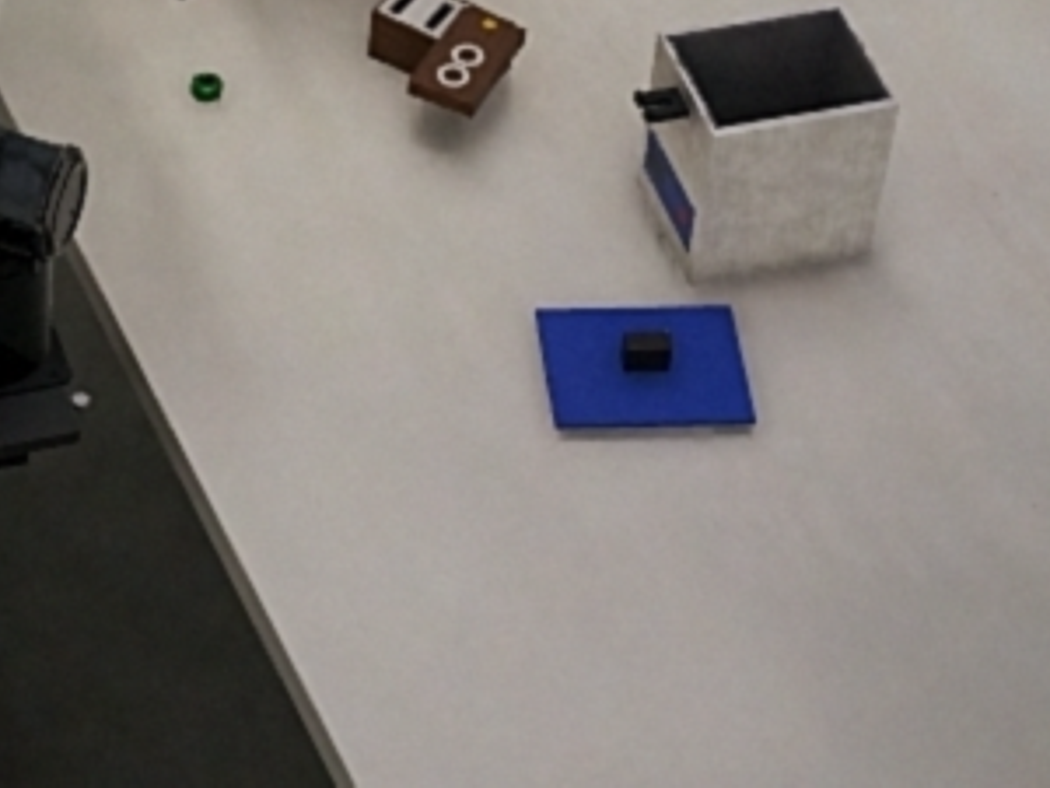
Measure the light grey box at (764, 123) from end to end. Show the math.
Real size ≈ 14.8 cm
Edges: (747, 18), (789, 269)
Size in pixels = √((789 − 747)² + (269 − 18)²) = 254 px
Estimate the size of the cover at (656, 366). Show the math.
Real size ≈ 11.2 cm
Edges: (546, 369), (744, 364)
Size in pixels = √((744 − 546)² + (369 − 364)²) = 198 px
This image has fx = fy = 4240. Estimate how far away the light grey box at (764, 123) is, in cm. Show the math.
Distance from the camera = focal length × real size / size in pixels = 4240 × 14.8 / 254 = 247.1 cm
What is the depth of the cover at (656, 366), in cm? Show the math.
Distance from the camera = focal length × real size / size in pixels = 4240 × 11.2 / 198 = 239.8 cm
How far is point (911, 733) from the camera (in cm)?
218.9
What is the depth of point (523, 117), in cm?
252.8
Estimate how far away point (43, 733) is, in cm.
309.5
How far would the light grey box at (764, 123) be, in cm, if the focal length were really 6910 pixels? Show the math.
Distance from the camera = focal length × real size / size in pixels = 6910 × 14.8 / 254 = 402.6 cm
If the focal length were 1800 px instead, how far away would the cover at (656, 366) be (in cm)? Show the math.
Distance from the camera = focal length × real size / size in pixels = 1800 × 11.2 / 198 = 101.8 cm
